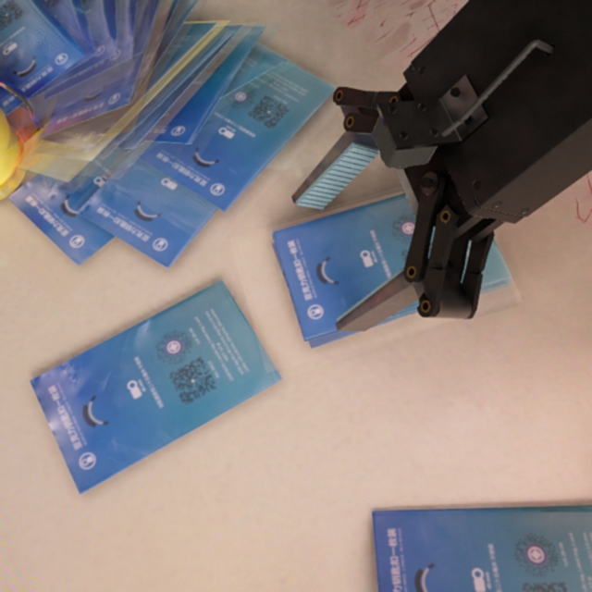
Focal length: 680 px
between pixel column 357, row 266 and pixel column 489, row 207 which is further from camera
Pixel column 357, row 266 is deeper.
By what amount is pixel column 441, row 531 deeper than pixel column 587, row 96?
About 0.099 m.
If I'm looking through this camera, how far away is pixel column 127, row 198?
It's 0.473 m away.
